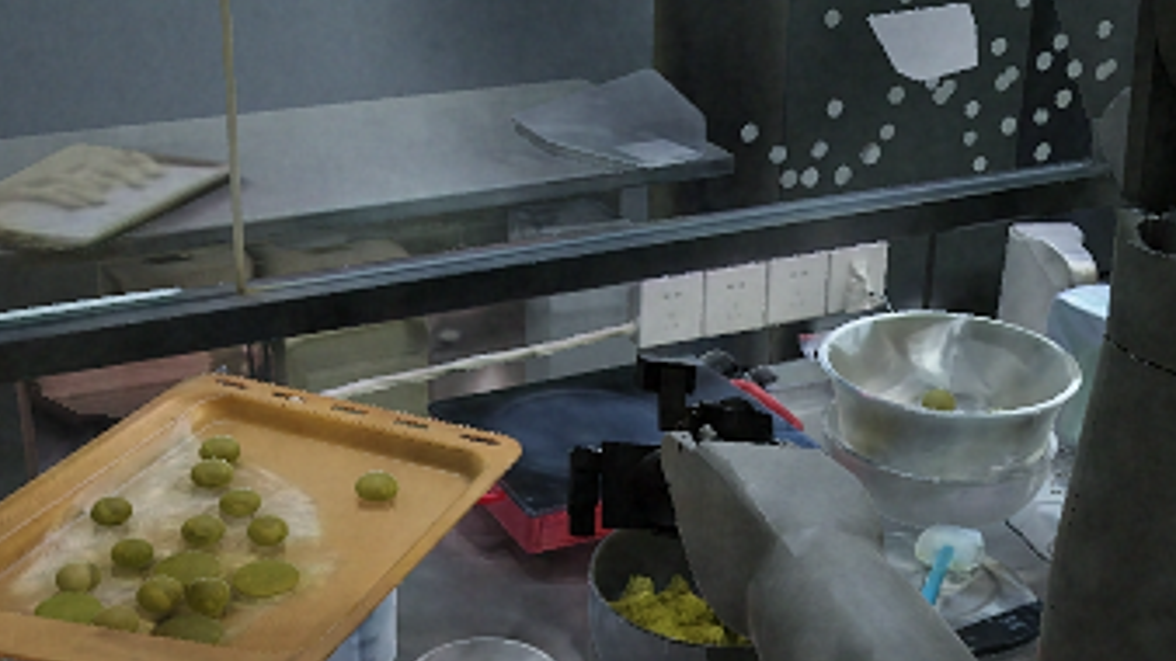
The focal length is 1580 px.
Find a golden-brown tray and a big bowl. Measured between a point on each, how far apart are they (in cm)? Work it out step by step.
Golden-brown tray: pixel (144, 450), depth: about 144.2 cm
Big bowl: pixel (1042, 377), depth: about 164.6 cm
Gap across the image: about 89.4 cm
Depth gap = 164.6 - 144.2 = 20.4 cm
Straight-line distance = sqrt(gap across the image^2 + depth gap^2) = sqrt(89.4^2 + 20.4^2) = 91.7 cm
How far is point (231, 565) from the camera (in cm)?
128.9
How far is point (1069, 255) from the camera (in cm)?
183.1
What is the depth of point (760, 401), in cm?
180.2
